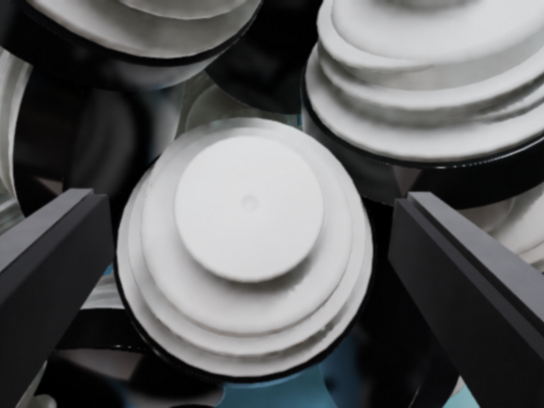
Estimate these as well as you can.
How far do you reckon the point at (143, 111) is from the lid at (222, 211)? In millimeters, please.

About 47 mm.

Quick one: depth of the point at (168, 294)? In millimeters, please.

About 96 mm.

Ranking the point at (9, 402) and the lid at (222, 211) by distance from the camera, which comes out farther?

The lid at (222, 211).

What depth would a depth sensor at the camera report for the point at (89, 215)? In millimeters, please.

About 68 mm.

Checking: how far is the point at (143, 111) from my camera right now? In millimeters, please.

About 118 mm.

